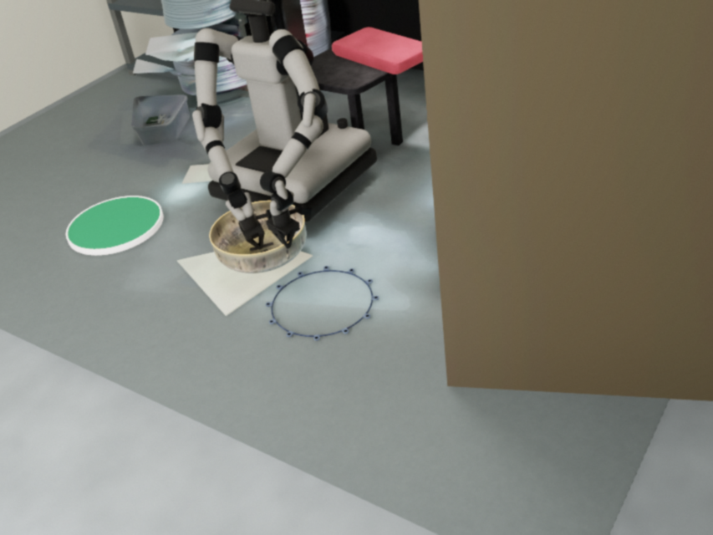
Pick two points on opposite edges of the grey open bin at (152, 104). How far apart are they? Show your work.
Real size: about 27.0 cm
Edge pixels: (132, 121), (188, 119)
Apparent size = sqrt((188 - 132)^2 + (121 - 119)^2) = 56 px
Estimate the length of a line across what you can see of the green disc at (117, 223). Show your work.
Real size: about 37.0 cm
Edge pixels: (67, 241), (161, 209)
Apparent size = sqrt((161 - 67)^2 + (241 - 209)^2) = 99 px
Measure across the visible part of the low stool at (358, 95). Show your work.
Real size: about 21.8 cm
Edge pixels: (350, 118), (371, 66)
Apparent size = sqrt((371 - 350)^2 + (118 - 66)^2) = 56 px
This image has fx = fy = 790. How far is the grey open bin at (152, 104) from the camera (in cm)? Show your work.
Depth = focal length * real size / apparent size = 790 * 27.0 / 56 = 380.9 cm
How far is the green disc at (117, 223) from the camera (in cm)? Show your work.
Depth = focal length * real size / apparent size = 790 * 37.0 / 99 = 295.3 cm
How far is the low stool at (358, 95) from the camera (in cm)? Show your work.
Depth = focal length * real size / apparent size = 790 * 21.8 / 56 = 307.5 cm
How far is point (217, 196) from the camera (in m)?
3.051
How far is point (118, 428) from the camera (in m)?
2.248
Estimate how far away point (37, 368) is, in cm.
249.9
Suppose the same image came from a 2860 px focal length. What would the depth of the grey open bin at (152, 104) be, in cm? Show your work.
Depth = focal length * real size / apparent size = 2860 * 27.0 / 56 = 1378.9 cm
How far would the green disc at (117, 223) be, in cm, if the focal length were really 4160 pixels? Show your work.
Depth = focal length * real size / apparent size = 4160 * 37.0 / 99 = 1554.7 cm
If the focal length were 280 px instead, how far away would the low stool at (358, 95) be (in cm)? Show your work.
Depth = focal length * real size / apparent size = 280 * 21.8 / 56 = 109.0 cm
